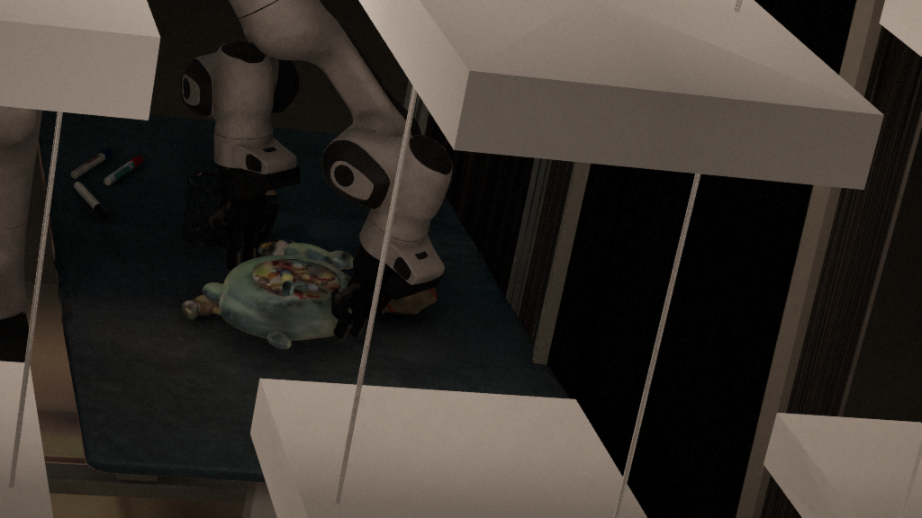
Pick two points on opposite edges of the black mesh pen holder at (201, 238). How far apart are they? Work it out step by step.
True size ≈ 12.6 cm
Edges: (197, 244), (206, 171)
Apparent size = sqrt((206 - 197)^2 + (244 - 171)^2) = 74 px
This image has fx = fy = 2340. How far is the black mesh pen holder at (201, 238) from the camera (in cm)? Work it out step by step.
Distance = focal length * true size / apparent size = 2340 * 12.6 / 74 = 398.4 cm
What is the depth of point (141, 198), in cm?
397.8
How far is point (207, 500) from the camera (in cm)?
455.9
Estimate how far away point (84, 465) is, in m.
4.539
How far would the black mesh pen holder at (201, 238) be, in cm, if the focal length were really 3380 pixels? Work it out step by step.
Distance = focal length * true size / apparent size = 3380 * 12.6 / 74 = 575.5 cm
